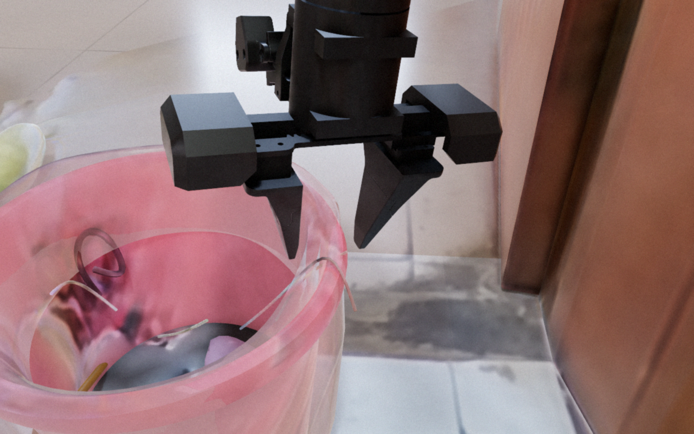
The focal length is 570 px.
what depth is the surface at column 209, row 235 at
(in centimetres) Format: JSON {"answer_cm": 43.8}
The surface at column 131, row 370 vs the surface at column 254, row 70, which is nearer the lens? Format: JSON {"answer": "surface at column 254, row 70"}
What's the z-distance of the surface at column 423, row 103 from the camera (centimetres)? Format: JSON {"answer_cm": 33.9}
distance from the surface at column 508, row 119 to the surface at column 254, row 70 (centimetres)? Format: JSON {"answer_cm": 48.1}
